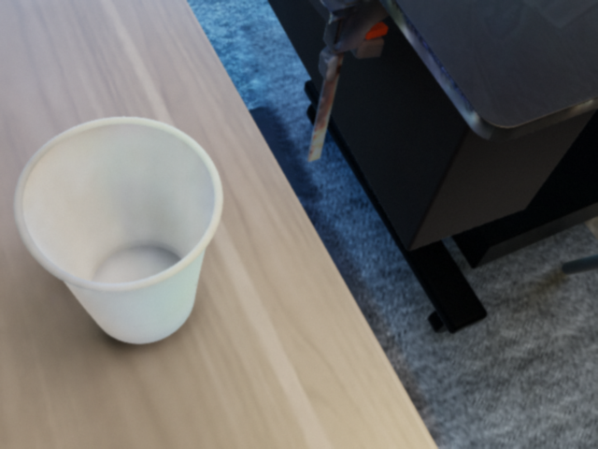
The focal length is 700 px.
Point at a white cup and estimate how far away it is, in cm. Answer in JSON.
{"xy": [146, 188], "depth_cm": 37.1}
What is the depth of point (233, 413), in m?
0.374
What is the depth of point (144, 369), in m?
0.382
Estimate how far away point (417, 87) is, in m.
0.604
